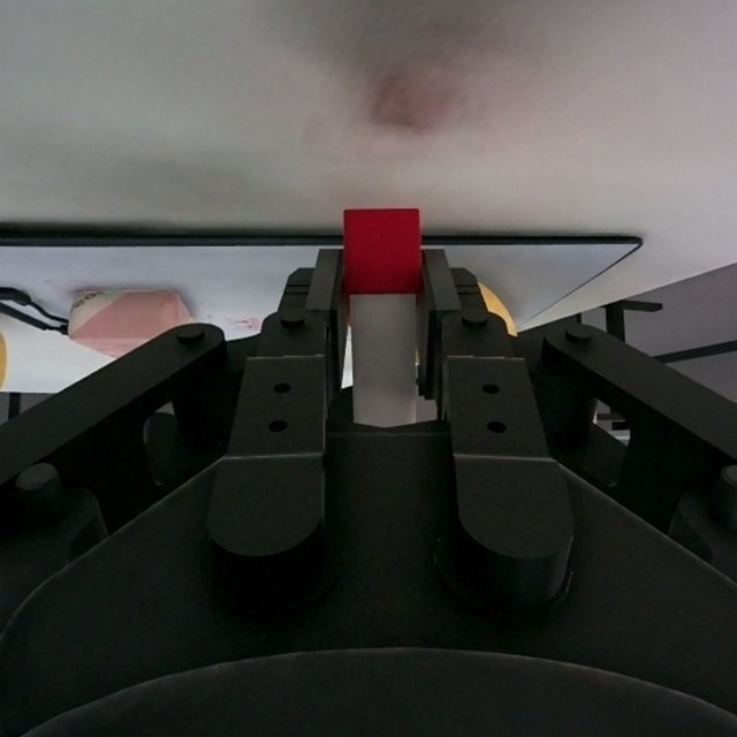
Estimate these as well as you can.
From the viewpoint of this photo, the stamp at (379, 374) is 5.5 inches away.
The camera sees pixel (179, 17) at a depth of 5.0 inches.
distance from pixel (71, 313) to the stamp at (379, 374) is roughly 8.7 inches
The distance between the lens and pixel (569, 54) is 5.4 inches.
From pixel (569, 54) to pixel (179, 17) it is 3.3 inches.
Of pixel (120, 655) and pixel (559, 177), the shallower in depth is pixel (120, 655).
